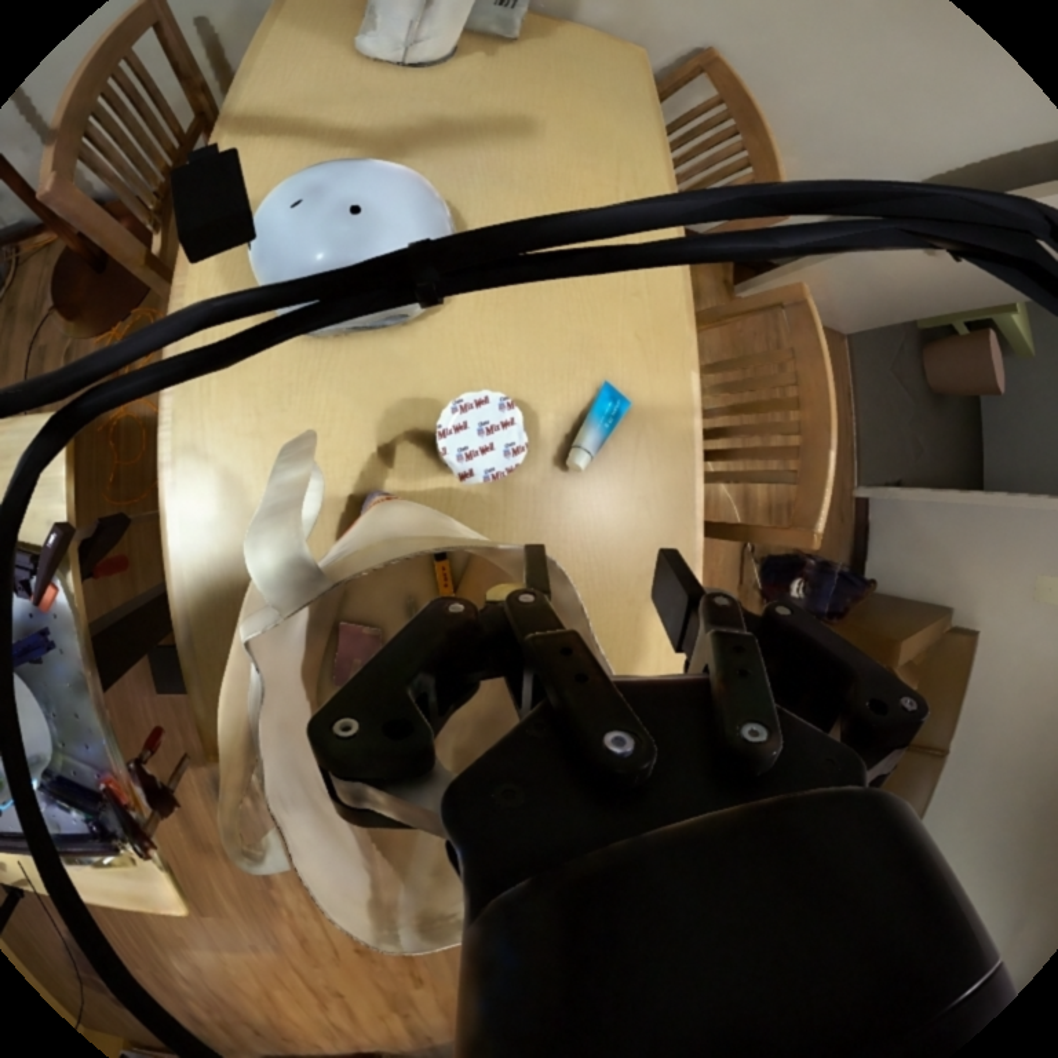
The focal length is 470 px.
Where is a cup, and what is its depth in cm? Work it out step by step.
Pixel: (464, 430)
Edge pixels: (473, 392), (488, 482)
Size in pixels = √((488 − 473)² + (482 − 392)²) = 91 px
Actual size ≈ 9.5 cm
Depth = focal length × actual size ÷ size in pixels = 470 × 9.5 ÷ 91 = 49.1 cm
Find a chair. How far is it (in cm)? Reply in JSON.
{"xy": [752, 139], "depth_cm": 62.1}
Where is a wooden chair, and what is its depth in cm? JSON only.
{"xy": [98, 230], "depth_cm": 34.7}
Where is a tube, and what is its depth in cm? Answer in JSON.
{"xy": [602, 413], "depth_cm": 59.0}
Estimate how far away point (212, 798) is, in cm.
109.4
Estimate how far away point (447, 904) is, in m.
0.268
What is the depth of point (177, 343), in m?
0.407
